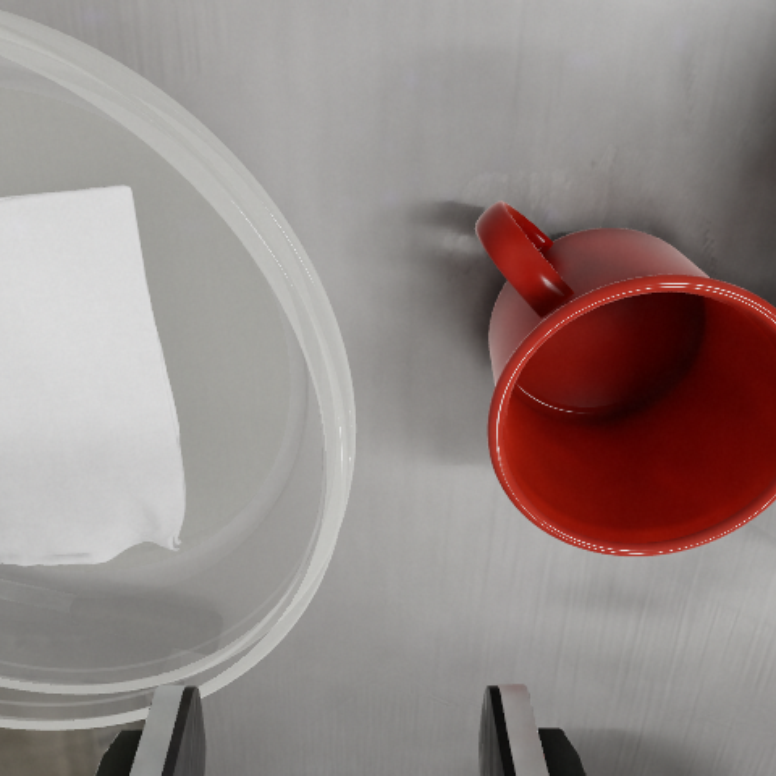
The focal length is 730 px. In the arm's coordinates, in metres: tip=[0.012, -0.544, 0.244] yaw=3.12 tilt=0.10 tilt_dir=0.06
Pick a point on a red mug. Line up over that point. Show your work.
Red mug: pixel (613, 411)
Going straight down, the gripper lands at: (391, 338)
Error right in the image: about 0.090 m
Error up in the image: about -0.028 m
Image right, in the arm's axes = (cos(yaw), sin(yaw)) = (cos(3.12), sin(3.12)) = (-1.000, 0.022)
Image up, in the arm's axes = (-sin(yaw), cos(yaw)) = (-0.022, -1.000)
Move = error right * image right + error up * image up = 0.090 * (-1.000, 0.022) + (-0.028) * (-0.022, -1.000) = (-0.089, 0.030) m
Target = tip + move = (0.012, -0.544) + (-0.089, 0.030) = (-0.077, -0.514) m
Distance to move = sqrt((-0.089)^2 + 0.030^2) = 0.094 m
Already lined up (within 0.02 m)? 0.094 >= 0.02, so no
